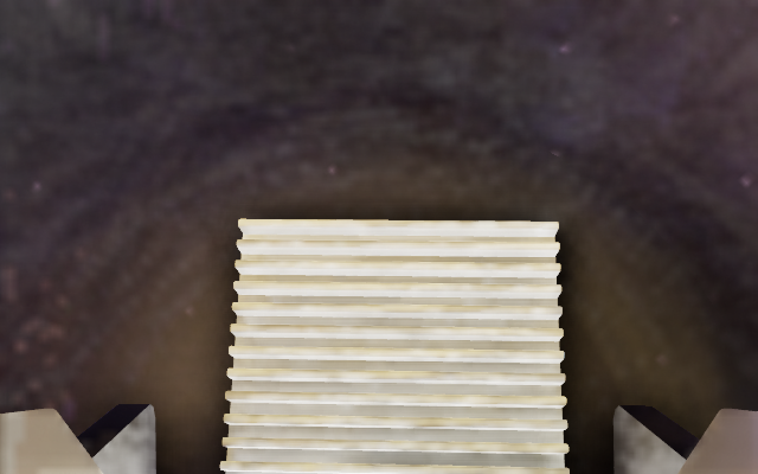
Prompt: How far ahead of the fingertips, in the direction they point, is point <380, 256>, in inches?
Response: Approx. 0.4in

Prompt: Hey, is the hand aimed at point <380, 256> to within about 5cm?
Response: Yes

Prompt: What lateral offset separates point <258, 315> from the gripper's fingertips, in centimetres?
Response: Left by 2.2cm

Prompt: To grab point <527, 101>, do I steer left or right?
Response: Right

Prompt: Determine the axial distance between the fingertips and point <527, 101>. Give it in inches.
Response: Approx. 0.4in

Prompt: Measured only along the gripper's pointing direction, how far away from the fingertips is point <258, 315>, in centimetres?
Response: Approx. 0.7cm

